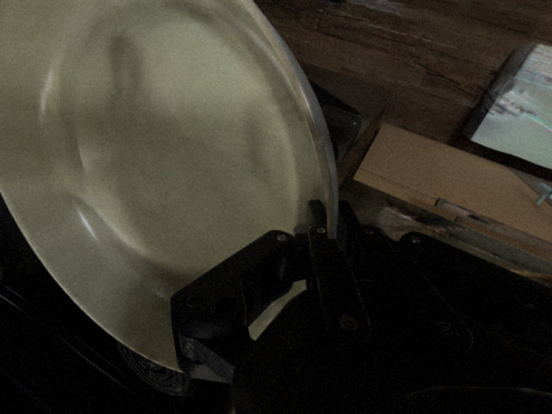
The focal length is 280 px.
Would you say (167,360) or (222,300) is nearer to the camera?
(222,300)

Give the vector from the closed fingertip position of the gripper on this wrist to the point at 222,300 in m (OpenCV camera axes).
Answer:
(-0.048, 0.024, -0.086)

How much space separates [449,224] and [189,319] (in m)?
0.26

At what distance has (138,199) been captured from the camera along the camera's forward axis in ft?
0.82

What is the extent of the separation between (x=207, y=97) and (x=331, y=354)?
0.17m

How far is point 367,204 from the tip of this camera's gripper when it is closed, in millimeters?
103

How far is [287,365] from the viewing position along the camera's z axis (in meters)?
0.07

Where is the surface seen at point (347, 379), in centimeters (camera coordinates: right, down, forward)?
(1.7, 4.0, 6.4)

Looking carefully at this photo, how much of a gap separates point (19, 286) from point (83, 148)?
1.595 ft

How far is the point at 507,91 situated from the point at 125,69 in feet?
2.95

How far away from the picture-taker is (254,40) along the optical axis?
6.01 inches

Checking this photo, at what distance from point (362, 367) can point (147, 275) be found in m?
0.27

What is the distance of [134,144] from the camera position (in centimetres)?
22.6

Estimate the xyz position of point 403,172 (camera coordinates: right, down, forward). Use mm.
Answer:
(224, -60, 485)

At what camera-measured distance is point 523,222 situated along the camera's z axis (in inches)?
17.05

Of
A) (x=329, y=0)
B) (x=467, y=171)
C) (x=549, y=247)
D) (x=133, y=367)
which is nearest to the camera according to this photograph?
(x=549, y=247)

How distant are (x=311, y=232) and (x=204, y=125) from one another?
0.381ft

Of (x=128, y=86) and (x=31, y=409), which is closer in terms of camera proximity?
(x=128, y=86)

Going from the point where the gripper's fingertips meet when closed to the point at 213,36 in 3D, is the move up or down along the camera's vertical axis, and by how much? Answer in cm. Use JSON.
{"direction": "up", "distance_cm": 10.7}

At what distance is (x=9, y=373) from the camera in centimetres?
50.5

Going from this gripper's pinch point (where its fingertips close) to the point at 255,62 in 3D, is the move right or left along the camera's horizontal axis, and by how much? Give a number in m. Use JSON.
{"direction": "left", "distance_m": 0.043}

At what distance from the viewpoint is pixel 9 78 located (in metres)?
0.21

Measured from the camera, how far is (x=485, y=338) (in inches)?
3.00

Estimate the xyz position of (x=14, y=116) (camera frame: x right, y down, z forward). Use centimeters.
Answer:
(-21.4, -7.4, 22.5)

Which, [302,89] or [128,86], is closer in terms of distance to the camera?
[302,89]

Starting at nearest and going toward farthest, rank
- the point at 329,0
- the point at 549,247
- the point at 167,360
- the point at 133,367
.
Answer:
the point at 167,360
the point at 549,247
the point at 133,367
the point at 329,0

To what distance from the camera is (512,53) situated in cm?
77.0
